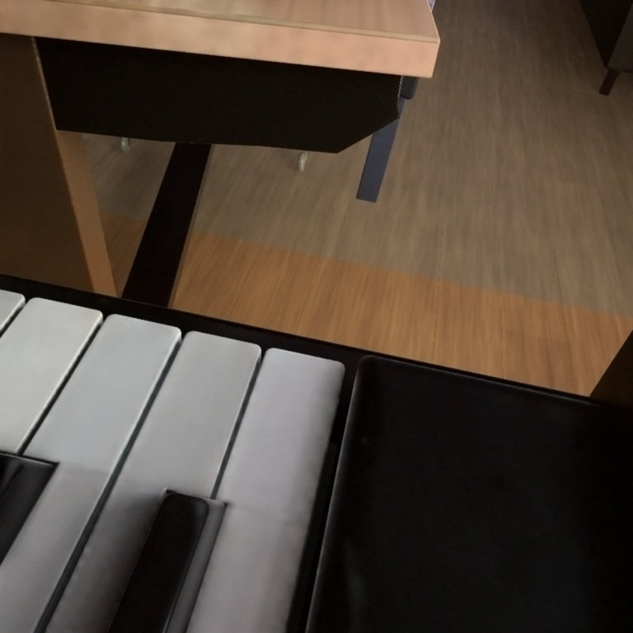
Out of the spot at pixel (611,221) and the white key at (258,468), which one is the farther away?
the spot at pixel (611,221)

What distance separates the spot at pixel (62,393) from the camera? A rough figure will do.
approx. 6 inches

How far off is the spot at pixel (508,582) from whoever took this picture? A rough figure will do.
approx. 5 inches

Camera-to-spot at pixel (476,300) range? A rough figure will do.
approx. 54 inches

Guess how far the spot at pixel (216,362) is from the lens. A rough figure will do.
approx. 7 inches

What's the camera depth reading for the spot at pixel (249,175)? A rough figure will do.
approx. 64 inches

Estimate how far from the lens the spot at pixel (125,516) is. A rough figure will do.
approx. 5 inches

